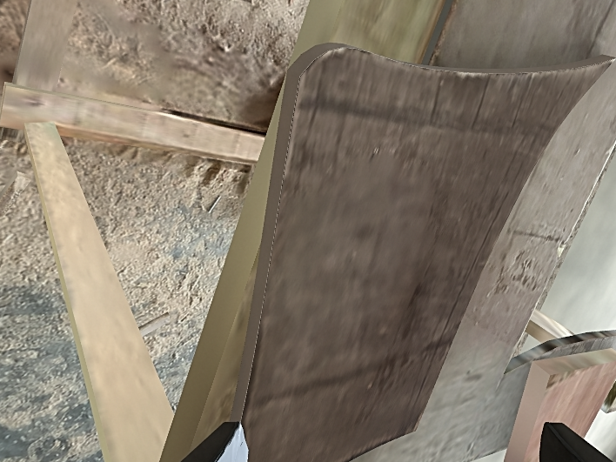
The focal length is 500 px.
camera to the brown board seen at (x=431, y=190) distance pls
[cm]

22.3 centimetres

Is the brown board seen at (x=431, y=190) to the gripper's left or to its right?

Right

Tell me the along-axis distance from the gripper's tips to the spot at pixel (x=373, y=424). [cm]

11.5 centimetres

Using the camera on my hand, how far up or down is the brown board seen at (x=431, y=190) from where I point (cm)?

Up by 3.6 centimetres

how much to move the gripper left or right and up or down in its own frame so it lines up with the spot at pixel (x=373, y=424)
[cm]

Left by 0.6 centimetres, then down by 10.0 centimetres

